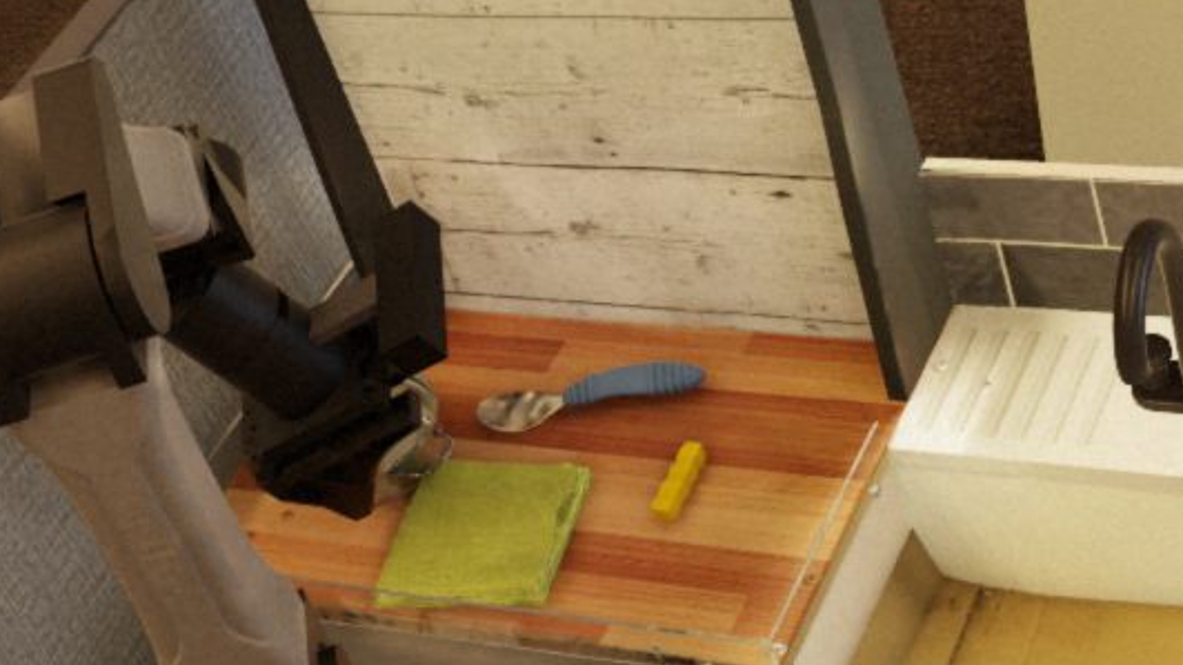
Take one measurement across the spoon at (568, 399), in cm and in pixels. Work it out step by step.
Real span: about 13.2 cm
Opposite edges: (480, 420), (701, 369)
Span in the image = sqrt((701 - 480)^2 + (420 - 369)^2) = 227 px
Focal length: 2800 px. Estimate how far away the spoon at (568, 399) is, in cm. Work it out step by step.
Distance from the camera = focal length * real span / span in the image = 2800 * 13.2 / 227 = 162.8 cm
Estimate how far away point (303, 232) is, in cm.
177.2
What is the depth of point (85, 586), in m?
1.587
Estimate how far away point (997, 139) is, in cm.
257.8
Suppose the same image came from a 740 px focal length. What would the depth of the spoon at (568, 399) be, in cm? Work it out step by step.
Distance from the camera = focal length * real span / span in the image = 740 * 13.2 / 227 = 43.0 cm
